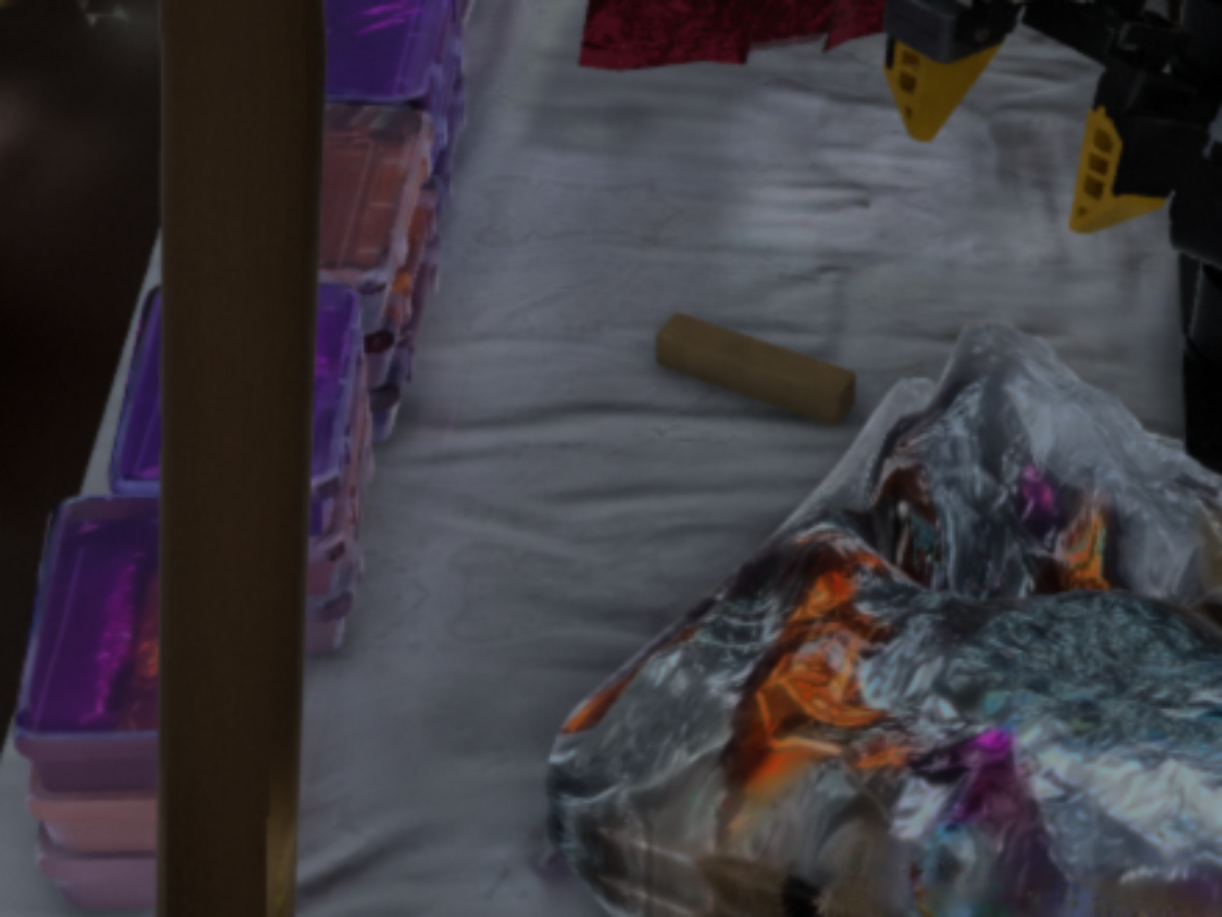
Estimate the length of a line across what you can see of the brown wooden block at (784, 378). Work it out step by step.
Real size ≈ 12.2 cm
Edge pixels: (656, 335), (855, 402)
Size in pixels = sqrt((855 - 656)^2 + (402 - 335)^2) = 210 px
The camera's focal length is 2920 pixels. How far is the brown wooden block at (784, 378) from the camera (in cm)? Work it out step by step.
Distance = focal length * real size / size in pixels = 2920 * 12.2 / 210 = 169.6 cm
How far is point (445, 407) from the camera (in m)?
1.680
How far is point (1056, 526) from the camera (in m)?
1.510
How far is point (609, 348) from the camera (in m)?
1.718
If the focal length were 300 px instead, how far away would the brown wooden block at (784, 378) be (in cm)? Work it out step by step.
Distance = focal length * real size / size in pixels = 300 * 12.2 / 210 = 17.4 cm
